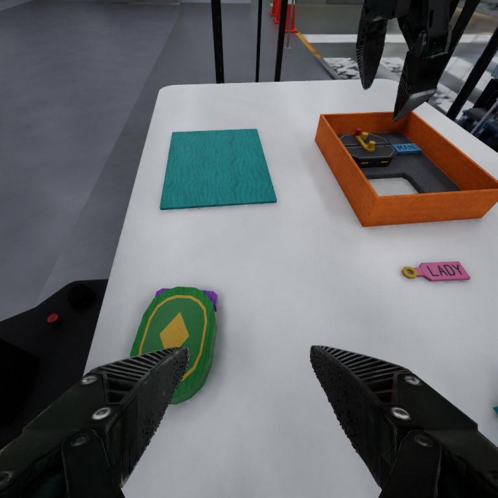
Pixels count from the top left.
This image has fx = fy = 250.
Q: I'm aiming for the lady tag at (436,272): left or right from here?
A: Easy: right.
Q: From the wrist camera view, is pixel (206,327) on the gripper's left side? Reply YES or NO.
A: YES.
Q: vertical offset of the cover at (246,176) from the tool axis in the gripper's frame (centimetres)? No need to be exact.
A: Move the gripper 16 centimetres up.
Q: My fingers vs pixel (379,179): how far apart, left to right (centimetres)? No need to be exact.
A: Just about 19 centimetres to the right.
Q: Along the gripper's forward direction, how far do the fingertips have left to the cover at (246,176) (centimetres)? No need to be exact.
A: 21 centimetres more.
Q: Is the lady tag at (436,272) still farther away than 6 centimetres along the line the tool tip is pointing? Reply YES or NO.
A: YES.
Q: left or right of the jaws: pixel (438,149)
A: Right, that's it.
